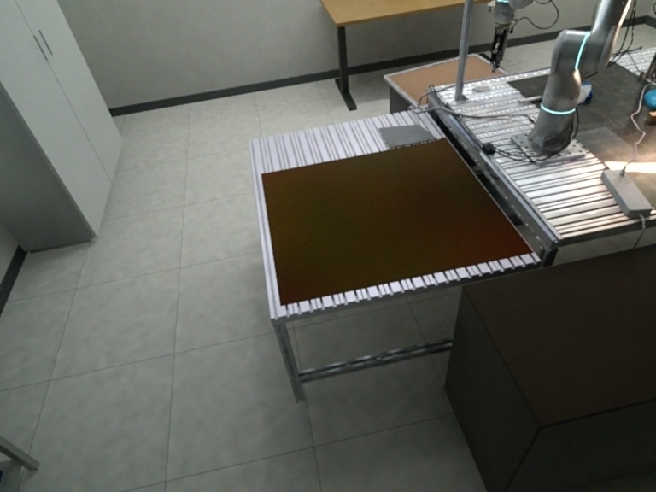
I'd like to know the distance between the flat grey sheet located at <403, 137> and the white power strip located at <633, 196>. Use a full sentence.
The Euclidean distance from the flat grey sheet located at <403, 137> to the white power strip located at <633, 196> measures 1.01 metres.

What's the camera depth reading for the flat grey sheet located at <403, 137>? Use a full sentence.
The camera's distance to the flat grey sheet located at <403, 137> comes out to 2.20 metres.

How far back from the lens is the white power strip located at <633, 196>? Use a full sentence.
The camera's distance to the white power strip located at <633, 196> comes out to 1.55 metres.

